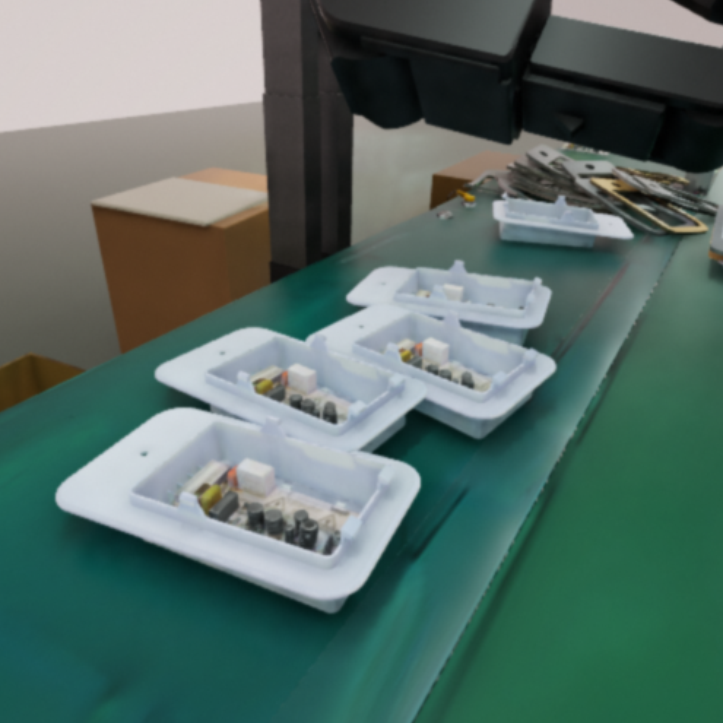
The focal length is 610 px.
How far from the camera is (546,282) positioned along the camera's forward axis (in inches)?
26.64

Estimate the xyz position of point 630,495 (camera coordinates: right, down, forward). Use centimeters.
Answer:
(16.8, 8.4, 37.1)

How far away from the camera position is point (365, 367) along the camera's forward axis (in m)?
0.426

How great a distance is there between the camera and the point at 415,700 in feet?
0.819

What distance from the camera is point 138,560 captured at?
31.5 centimetres

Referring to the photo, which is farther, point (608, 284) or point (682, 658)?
point (608, 284)

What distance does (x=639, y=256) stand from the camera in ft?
2.516

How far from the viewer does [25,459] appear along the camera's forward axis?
38.5 centimetres

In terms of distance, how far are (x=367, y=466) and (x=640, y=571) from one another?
15.7 cm

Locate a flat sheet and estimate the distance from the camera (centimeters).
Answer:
[190,206], 164.0 centimeters

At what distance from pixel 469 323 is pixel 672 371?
0.178 metres

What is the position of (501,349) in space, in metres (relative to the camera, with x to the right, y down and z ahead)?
(0.106, -0.008, 0.458)

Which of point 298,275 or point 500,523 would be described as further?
point 298,275

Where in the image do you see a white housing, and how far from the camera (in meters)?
(513, 225), 0.785 meters

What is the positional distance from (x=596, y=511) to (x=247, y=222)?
1.405 metres

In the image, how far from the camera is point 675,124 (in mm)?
428

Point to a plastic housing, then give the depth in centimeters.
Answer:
[495, 384], 39.9 centimeters

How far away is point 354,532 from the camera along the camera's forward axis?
272mm

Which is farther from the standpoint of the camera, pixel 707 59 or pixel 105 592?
pixel 707 59

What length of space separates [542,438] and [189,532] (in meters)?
0.243
